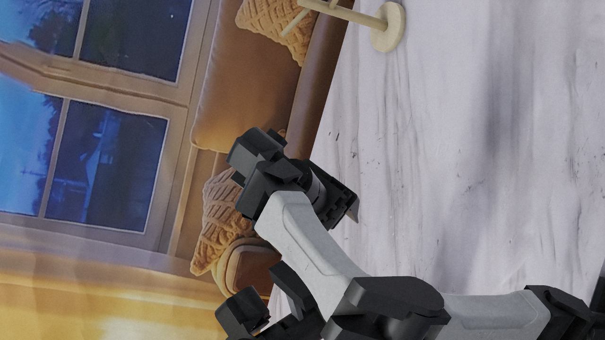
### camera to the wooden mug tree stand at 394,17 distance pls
about 2.33 m

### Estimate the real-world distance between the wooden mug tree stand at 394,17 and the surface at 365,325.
about 0.89 m

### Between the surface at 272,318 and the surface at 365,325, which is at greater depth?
the surface at 272,318

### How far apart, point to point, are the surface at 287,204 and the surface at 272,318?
about 0.92 m

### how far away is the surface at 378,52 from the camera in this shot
about 2.38 m

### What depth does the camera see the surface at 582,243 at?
about 1.87 m

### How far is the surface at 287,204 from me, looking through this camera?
about 1.64 m

